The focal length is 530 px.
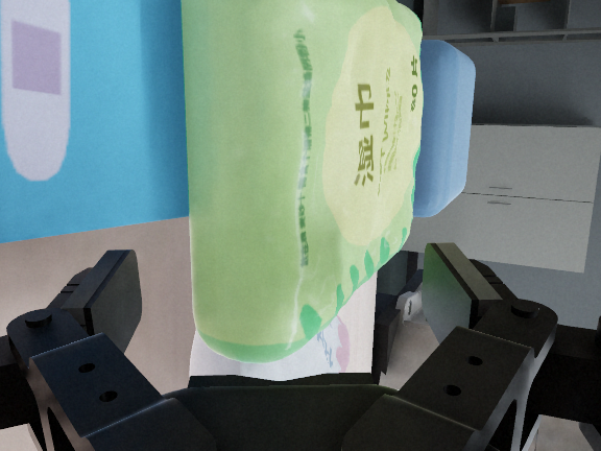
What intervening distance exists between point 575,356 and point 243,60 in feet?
0.30

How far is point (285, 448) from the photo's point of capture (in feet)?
0.24

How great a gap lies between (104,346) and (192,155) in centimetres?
5.8

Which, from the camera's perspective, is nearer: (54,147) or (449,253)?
(54,147)

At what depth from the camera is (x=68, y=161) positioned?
10.5cm

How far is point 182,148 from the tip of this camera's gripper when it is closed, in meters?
0.04

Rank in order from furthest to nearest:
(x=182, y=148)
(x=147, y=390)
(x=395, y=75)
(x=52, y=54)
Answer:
1. (x=395, y=75)
2. (x=182, y=148)
3. (x=52, y=54)
4. (x=147, y=390)

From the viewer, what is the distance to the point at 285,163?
12.6 centimetres

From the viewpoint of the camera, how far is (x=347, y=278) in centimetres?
16.8

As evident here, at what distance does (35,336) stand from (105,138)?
4.3 centimetres

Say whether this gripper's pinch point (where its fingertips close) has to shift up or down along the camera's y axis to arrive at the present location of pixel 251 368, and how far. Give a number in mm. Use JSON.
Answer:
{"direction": "down", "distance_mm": 32}

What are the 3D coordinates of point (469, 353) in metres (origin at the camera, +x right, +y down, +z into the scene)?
(0.026, 0.020, 0.085)

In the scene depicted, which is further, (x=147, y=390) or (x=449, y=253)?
(x=449, y=253)

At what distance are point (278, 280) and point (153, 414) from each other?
0.07m

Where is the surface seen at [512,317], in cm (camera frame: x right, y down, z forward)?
(4.1, 1.8, 10.6)

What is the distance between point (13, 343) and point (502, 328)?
0.302 feet

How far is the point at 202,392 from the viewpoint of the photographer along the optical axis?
0.09m

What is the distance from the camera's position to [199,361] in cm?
18.3

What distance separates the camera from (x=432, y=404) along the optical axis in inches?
2.89

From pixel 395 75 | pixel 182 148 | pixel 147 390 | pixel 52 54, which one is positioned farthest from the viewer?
pixel 395 75

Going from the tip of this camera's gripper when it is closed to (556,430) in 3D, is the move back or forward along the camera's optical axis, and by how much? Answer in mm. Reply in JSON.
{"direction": "forward", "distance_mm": 317}

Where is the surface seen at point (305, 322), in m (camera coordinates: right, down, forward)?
(0.001, 0.025, 0.140)

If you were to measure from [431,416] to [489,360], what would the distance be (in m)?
0.02

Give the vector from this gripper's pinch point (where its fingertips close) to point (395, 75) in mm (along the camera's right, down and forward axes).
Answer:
(39, -66, 33)

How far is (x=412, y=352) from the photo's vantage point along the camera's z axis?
528 millimetres

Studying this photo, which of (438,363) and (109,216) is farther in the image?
(109,216)

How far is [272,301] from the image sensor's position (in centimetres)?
13.3
